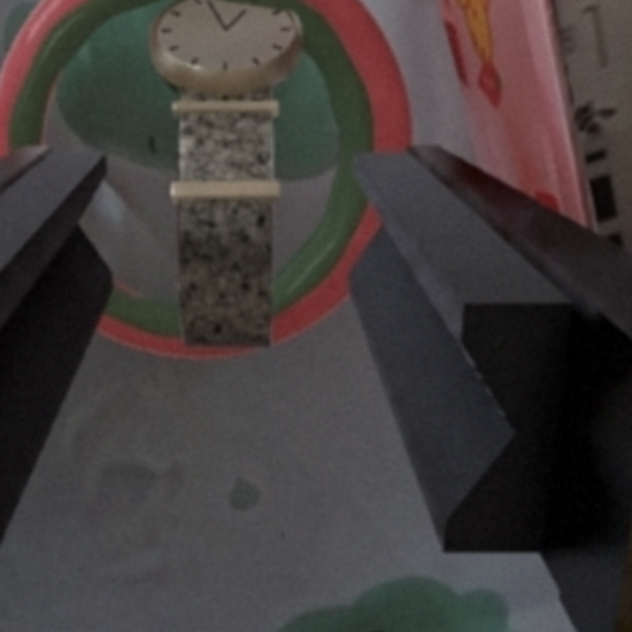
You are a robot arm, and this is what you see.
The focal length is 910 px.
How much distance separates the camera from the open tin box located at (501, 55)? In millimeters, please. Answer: It's roughly 177 mm from the lens.
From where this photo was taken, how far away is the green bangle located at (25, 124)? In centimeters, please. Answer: Its depth is about 15.6 cm.
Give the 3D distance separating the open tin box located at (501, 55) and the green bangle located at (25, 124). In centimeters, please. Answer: roughly 8.9 cm
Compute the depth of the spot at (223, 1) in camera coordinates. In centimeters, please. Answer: Somewhere near 16.6 cm.
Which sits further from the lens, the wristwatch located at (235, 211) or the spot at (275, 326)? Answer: The spot at (275, 326), I'd say.
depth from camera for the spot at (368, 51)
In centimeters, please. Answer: Looks like 17.9 cm.
